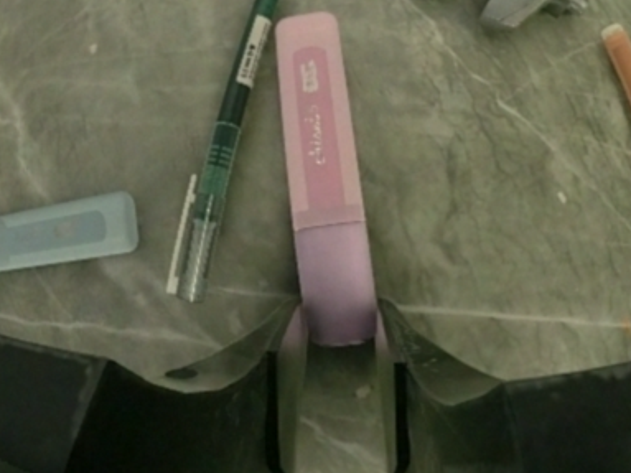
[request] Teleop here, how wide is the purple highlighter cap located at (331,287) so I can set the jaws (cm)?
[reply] My estimate is 2.3 cm.
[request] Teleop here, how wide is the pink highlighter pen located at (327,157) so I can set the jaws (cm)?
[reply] My estimate is 2.3 cm.
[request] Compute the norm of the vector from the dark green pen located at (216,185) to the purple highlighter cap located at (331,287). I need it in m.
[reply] About 0.055 m, straight-line.
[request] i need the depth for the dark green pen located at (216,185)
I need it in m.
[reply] I'd estimate 0.144 m.
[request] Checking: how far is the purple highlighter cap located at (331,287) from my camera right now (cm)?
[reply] The camera is 13.0 cm from the purple highlighter cap located at (331,287).
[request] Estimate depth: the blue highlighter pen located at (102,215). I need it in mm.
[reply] Roughly 139 mm.
